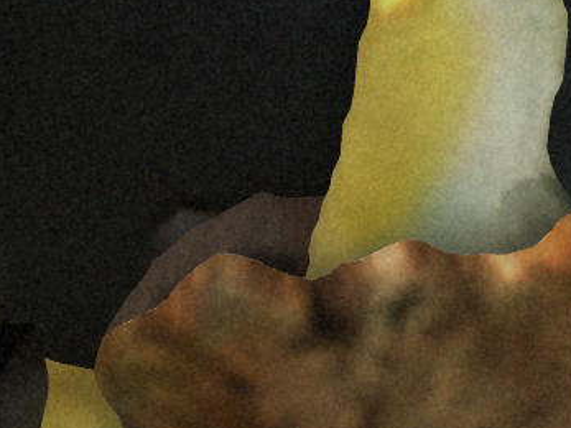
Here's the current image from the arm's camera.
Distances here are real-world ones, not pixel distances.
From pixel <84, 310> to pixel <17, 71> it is 3.5 centimeters.
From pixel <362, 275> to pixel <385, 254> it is 0.4 centimeters.
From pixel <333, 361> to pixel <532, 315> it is 2.3 centimeters.
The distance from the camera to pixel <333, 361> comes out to 10.6 centimeters.
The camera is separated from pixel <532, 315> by 10.2 centimeters.
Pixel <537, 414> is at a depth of 10.7 centimeters.
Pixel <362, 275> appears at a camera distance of 10.5 centimeters.
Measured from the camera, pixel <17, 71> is 12.2 centimeters away.
